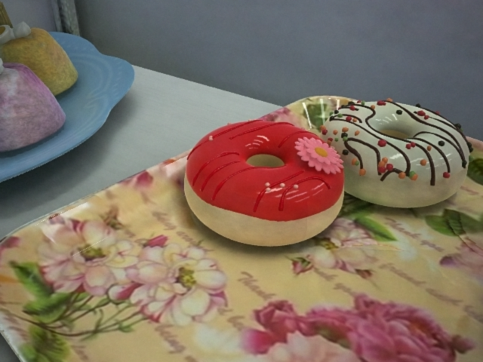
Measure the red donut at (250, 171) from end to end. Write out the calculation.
Real span: about 6.2 cm
Edge pixels: (184, 174), (344, 191)
Span in the image = sqrt((344 - 184)^2 + (191 - 174)^2) = 161 px
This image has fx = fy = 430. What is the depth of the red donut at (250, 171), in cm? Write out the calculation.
Distance = focal length * real span / span in the image = 430 * 6.2 / 161 = 16.6 cm
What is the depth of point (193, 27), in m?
0.412
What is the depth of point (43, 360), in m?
0.112
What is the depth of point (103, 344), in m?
0.131
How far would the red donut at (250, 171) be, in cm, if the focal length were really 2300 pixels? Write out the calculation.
Distance = focal length * real span / span in the image = 2300 * 6.2 / 161 = 88.6 cm
